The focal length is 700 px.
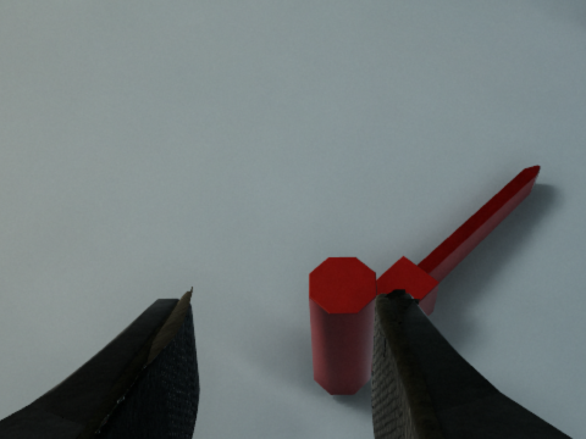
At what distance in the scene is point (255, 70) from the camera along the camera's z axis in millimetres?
245

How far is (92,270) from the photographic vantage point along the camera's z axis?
0.202m

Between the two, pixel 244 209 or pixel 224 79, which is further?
pixel 224 79

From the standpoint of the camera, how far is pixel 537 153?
21.3cm

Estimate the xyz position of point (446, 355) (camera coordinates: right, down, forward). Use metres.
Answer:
(0.021, 0.019, 0.095)

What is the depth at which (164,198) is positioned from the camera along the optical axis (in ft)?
0.707

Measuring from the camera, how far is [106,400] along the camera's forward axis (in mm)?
89

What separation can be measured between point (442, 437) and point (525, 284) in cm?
12.2

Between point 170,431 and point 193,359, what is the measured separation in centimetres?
1.7

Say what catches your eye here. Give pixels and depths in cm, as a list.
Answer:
- red toy (336, 321): 14.3 cm

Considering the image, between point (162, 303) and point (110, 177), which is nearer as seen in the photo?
point (162, 303)

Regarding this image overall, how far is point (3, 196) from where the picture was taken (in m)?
0.221

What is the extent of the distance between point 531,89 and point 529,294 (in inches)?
3.08

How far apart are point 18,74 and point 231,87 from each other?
7.7 centimetres

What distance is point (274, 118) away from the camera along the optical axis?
0.231 metres

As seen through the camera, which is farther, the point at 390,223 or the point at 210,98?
the point at 210,98

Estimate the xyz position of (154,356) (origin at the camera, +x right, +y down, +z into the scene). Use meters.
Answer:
(-0.019, 0.019, 0.099)

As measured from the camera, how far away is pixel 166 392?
107mm
